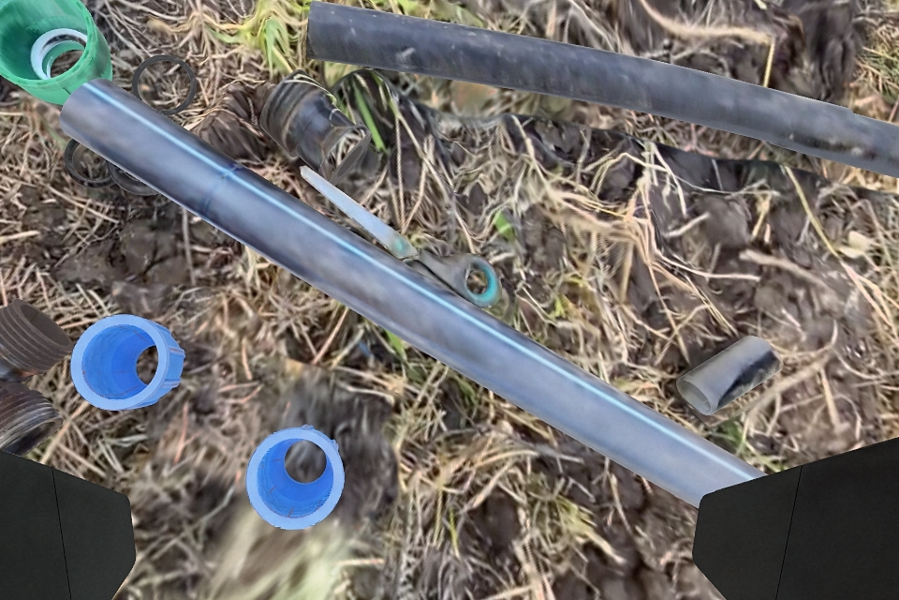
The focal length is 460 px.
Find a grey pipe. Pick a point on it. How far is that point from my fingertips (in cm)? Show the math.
Where the fingertips would meet: pixel (413, 482), depth ≈ 7.0 cm
Grey pipe: pixel (198, 163), depth ≈ 17.9 cm
Forward = object depth - fingertip depth = 17.9 - 7.0 = 10.9 cm
Right of the fingertips ≈ -7.6 cm
Down from the fingertips ≈ -8.2 cm
Straight-line distance = sqrt(forward^2 + right^2 + down^2) = sqrt(10.9^2 + (-7.6)^2 + (-8.2)^2) = 15.6 cm
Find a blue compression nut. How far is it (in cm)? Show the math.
Position in the image: (109, 359)
Edge pixels: (119, 409), (134, 316)
Apparent size = sqrt((134 - 119)^2 + (409 - 316)^2) = 94 px
True size ≈ 5.3 cm
Depth = focal length * true size / apparent size = 460 * 5.3 / 94 = 25.9 cm
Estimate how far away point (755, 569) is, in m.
0.060
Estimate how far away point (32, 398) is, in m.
0.274
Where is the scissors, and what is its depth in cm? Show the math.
Position in the image: (449, 274)
Edge pixels: (300, 175), (501, 294)
Apparent size = sqrt((501 - 300)^2 + (294 - 175)^2) = 234 px
True size ≈ 16.4 cm
Depth = focal length * true size / apparent size = 460 * 16.4 / 234 = 32.2 cm
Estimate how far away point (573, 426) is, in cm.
18.3
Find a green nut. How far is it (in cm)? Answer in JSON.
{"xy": [61, 7], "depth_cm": 30.9}
